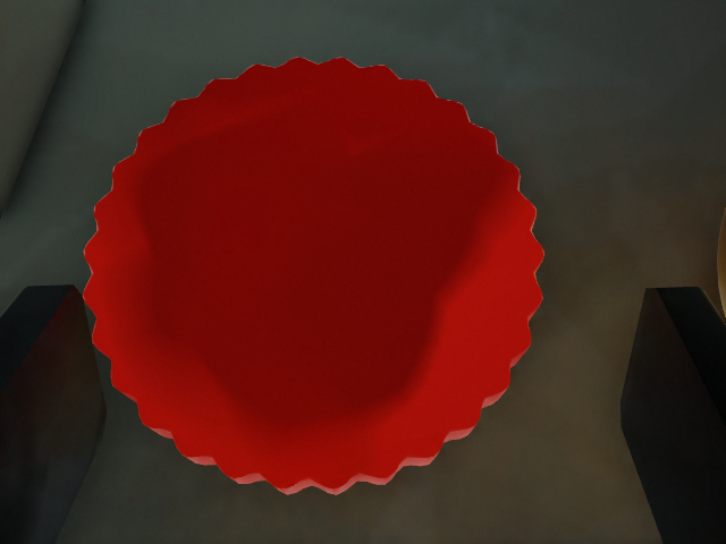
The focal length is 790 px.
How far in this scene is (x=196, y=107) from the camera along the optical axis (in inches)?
3.58

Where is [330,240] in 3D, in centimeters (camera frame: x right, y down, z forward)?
(-0.4, -0.3, 8.5)

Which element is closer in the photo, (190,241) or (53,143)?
(190,241)

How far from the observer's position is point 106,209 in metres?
0.087

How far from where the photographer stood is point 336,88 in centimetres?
9.2

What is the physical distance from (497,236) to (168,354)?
37mm

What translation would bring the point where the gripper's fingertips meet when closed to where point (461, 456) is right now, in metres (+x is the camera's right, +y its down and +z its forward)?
(0.017, 0.025, 0.033)

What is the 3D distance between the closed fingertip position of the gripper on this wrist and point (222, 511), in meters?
0.050

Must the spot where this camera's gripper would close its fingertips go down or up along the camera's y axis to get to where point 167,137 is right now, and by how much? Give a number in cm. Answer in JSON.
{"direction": "up", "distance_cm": 2.2}

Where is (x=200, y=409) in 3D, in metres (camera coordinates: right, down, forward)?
(-0.016, 0.014, 0.079)

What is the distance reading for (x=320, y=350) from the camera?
8.1 centimetres

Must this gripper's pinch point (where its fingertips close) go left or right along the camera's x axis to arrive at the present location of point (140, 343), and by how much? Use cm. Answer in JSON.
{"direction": "left", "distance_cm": 2.3}

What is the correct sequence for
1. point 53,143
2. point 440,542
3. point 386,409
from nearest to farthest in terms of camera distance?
point 386,409
point 440,542
point 53,143

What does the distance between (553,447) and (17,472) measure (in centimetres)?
8.8

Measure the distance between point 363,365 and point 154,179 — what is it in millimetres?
31

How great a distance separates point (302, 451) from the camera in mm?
78

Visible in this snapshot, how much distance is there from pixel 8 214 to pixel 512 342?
0.107 m

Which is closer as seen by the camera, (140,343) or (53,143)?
(140,343)

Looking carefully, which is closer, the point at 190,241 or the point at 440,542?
the point at 190,241

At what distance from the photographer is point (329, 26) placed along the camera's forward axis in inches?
6.35

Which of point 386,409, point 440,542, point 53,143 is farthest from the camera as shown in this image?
point 53,143

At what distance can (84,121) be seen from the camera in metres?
0.154

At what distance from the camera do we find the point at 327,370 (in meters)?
0.081

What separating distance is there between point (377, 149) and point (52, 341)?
0.041 m

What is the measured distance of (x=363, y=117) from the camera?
0.091m

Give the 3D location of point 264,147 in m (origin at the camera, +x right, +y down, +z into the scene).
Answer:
(-0.011, -0.014, 0.089)

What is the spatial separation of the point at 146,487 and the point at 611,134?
0.353 ft
